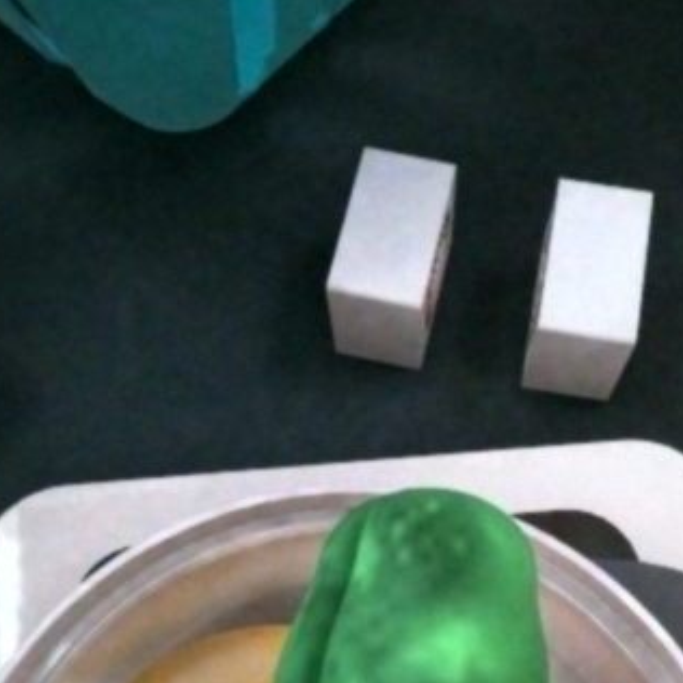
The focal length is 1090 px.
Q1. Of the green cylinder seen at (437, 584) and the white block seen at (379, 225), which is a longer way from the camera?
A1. It's the white block.

